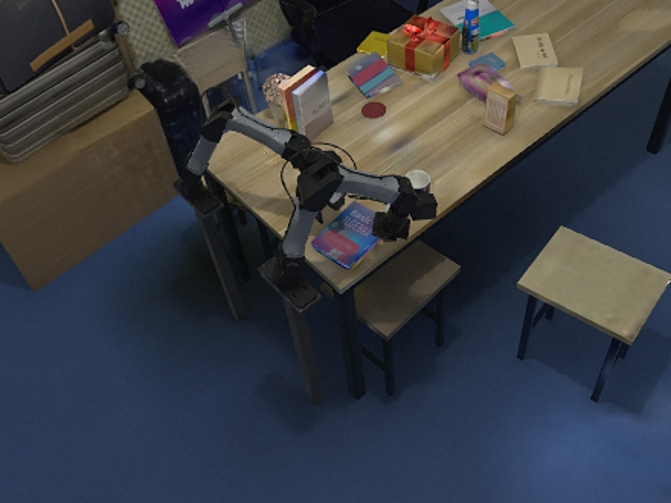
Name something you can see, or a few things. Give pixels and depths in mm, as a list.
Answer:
- blue book [346,233]: 2092 mm
- grey book [316,122]: 2375 mm
- stool [601,275]: 2293 mm
- cream softcover book [542,55]: 2552 mm
- gift box [418,43]: 2497 mm

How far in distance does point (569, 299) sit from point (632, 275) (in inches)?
9.02

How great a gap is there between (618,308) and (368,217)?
82.9 centimetres

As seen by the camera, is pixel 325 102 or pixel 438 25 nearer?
pixel 325 102

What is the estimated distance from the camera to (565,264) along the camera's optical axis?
91.83 inches

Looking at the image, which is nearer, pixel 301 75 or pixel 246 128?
pixel 246 128

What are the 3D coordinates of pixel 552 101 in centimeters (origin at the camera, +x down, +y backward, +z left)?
(-51.9, -239.8, -75.0)

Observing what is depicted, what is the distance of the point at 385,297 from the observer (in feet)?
7.56

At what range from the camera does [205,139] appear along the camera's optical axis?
2.00 metres

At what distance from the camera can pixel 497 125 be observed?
232.2cm

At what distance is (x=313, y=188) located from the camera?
1701 mm

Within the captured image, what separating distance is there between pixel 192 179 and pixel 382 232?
64.5cm

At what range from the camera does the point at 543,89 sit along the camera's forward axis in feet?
7.97

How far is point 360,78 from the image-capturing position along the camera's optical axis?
101.10 inches

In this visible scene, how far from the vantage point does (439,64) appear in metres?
2.52

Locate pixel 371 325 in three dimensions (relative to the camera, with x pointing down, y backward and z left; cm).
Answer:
(23.7, -224.2, -11.4)

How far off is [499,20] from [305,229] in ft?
4.69

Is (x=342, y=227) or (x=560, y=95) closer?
(x=342, y=227)
